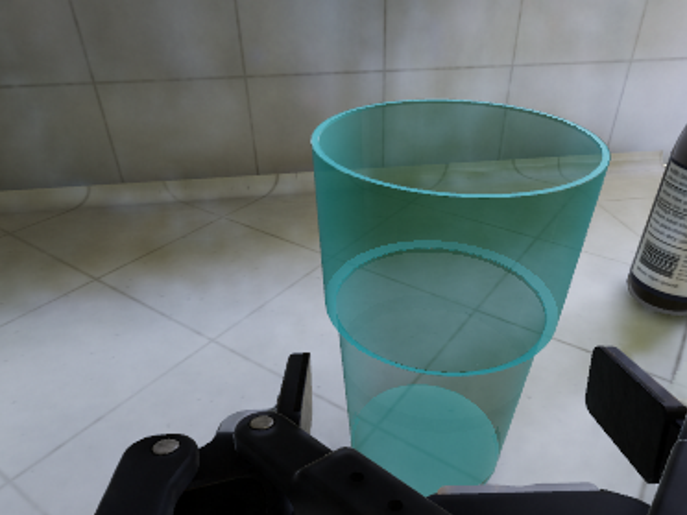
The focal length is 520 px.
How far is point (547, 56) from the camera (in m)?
0.432
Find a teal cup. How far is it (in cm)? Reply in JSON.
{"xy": [438, 346], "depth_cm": 14.6}
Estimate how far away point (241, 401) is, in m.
0.250
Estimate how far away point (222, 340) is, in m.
0.287
